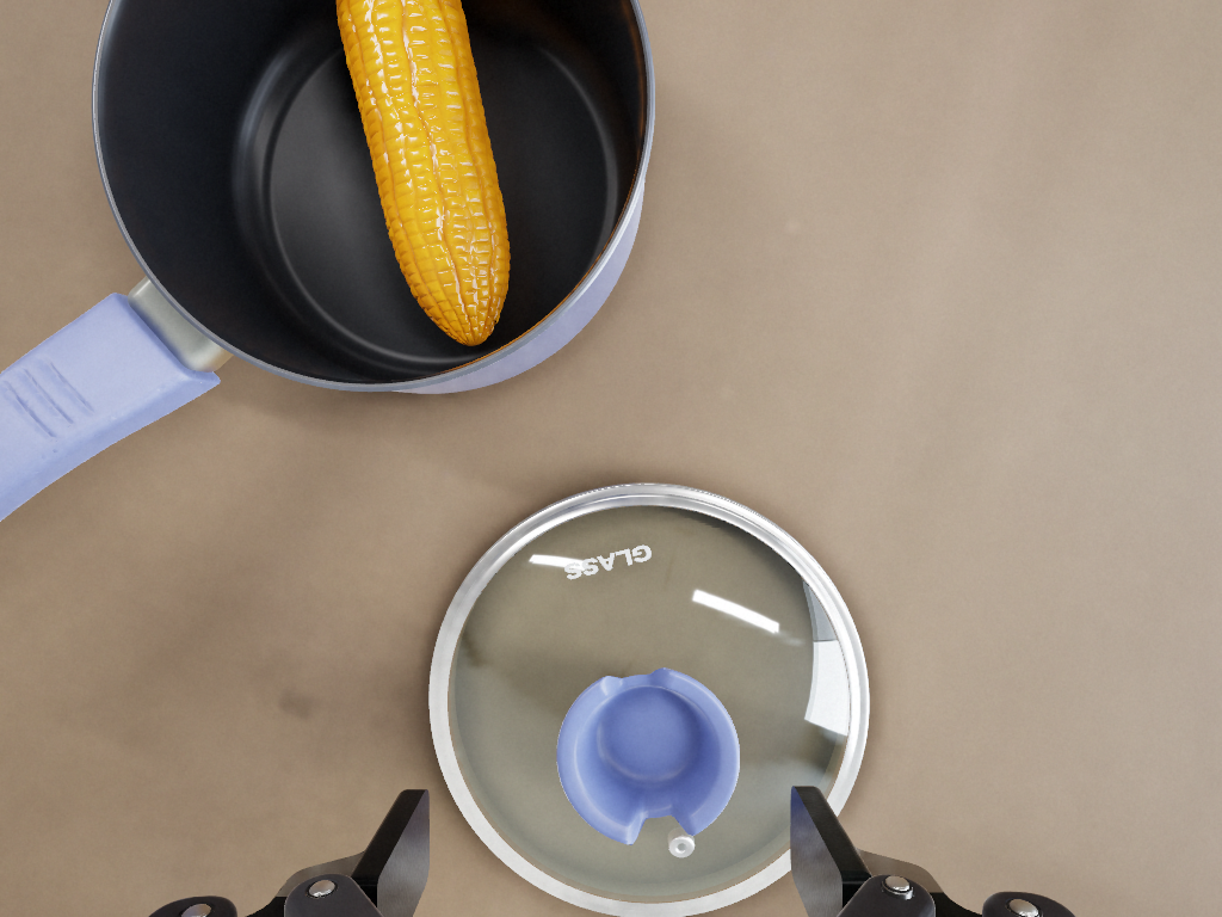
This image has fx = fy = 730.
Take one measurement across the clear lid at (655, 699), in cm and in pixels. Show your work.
Physical size ≈ 17.2 cm
Edges: (429, 699), (869, 699)
Size in pixels = 869 − 429 = 440 px
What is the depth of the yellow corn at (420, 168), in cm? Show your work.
Physical size ≈ 4.3 cm
Edges: (376, 179), (492, 153)
Size in pixels = √((492 − 376)² + (179 − 153)²) = 119 px
Distance from the camera = focal length × physical size ÷ size in pixels = 730 × 4.3 ÷ 119 = 26.4 cm
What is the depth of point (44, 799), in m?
0.312
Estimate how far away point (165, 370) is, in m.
0.230
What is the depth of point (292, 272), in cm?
29.7
